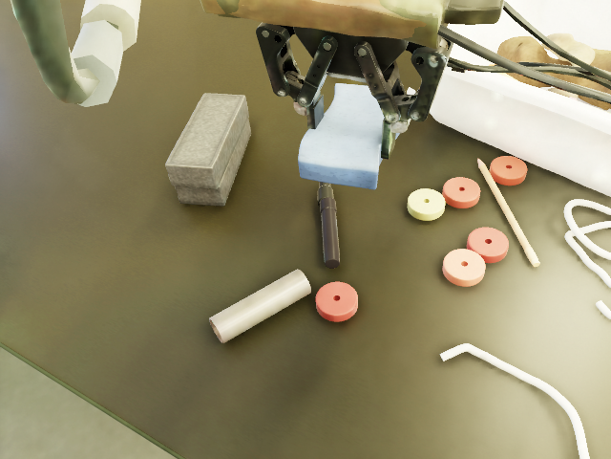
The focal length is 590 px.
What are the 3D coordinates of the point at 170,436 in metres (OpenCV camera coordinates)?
(-0.103, 0.157, 0.448)

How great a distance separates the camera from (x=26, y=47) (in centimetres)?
89.6

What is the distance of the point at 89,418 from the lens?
4.140ft

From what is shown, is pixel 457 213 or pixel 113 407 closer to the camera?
pixel 113 407

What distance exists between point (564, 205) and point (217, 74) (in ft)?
1.556

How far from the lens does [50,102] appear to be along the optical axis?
2.570 ft

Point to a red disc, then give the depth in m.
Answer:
(468, 190), 0.592 m

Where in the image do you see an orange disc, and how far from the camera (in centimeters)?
[465, 269], 52.4 centimeters

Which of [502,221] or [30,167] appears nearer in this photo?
[502,221]

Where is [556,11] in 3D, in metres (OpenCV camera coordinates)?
(0.317, -0.275, 0.745)

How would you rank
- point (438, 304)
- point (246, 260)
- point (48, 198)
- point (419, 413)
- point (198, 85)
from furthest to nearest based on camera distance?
point (198, 85) > point (48, 198) > point (246, 260) > point (438, 304) > point (419, 413)

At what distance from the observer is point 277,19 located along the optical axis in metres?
0.318

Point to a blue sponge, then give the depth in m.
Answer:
[348, 145], 0.467 m

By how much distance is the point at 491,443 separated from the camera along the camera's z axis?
426 mm

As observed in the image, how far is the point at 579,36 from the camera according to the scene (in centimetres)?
73.4

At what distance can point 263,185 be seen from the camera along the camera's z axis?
0.637 meters

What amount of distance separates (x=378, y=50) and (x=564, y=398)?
0.937 feet

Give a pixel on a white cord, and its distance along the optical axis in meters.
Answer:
(507,368), 0.460 meters

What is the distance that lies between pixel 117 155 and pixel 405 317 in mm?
395

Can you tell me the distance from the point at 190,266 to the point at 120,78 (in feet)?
1.230

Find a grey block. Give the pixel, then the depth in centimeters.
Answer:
(203, 156), 58.6 centimeters

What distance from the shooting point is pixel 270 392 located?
1.533 ft
